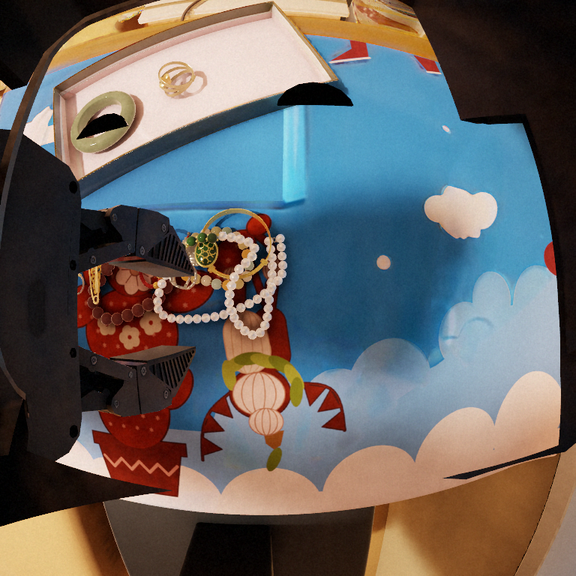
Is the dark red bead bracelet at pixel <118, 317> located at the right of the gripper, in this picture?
No.
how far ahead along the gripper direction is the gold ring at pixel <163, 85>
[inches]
0.9
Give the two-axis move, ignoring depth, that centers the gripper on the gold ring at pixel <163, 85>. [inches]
2.2 left / 9.2 up
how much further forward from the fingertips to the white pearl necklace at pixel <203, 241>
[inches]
0.9
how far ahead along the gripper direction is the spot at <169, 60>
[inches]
1.6
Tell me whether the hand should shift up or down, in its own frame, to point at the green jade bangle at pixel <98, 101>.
up
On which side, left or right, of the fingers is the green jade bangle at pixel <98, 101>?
left
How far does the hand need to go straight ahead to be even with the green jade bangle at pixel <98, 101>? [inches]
0.6
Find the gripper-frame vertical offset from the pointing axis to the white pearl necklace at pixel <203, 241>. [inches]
2.2 up
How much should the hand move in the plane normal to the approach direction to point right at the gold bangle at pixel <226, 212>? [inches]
0.9 right / 3.3 up
